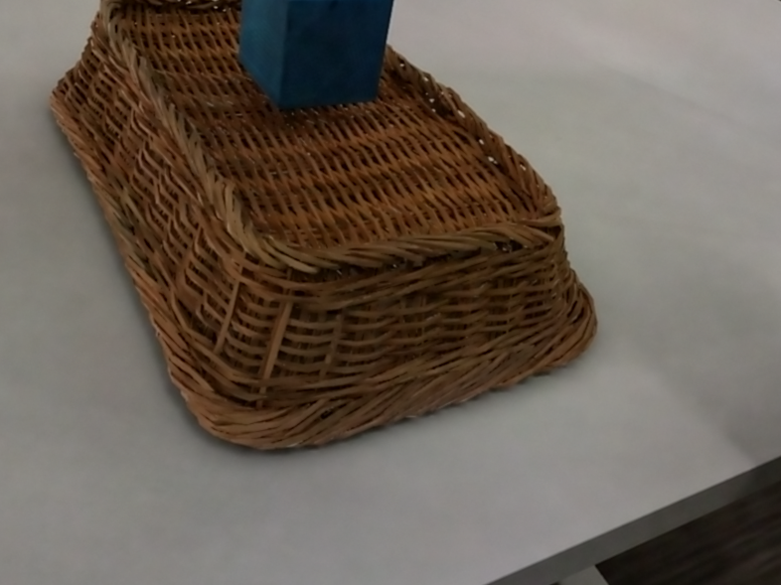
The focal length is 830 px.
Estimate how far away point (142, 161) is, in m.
0.370
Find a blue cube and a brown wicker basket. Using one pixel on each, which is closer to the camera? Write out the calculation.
Blue cube: at (334, 35), depth ≈ 35.1 cm
Brown wicker basket: at (260, 252), depth ≈ 28.6 cm
Comparison: 28.6 < 35.1
Closer to the camera: brown wicker basket
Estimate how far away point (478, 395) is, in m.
0.345
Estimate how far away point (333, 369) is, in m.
0.309
